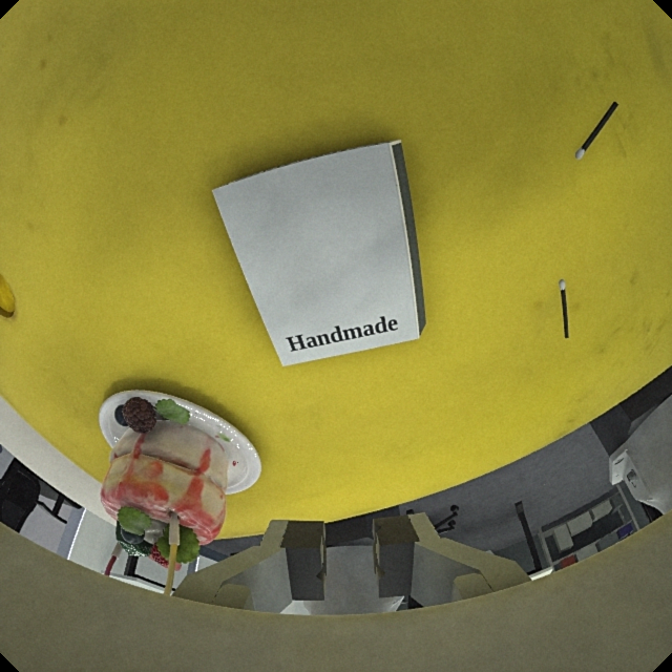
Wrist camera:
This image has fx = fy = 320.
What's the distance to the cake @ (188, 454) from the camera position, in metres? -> 0.163 metres.
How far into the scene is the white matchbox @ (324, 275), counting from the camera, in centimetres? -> 12.3 centimetres.
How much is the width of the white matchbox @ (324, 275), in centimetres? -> 6.9 centimetres.
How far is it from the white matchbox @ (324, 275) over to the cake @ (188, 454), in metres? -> 0.130 metres.
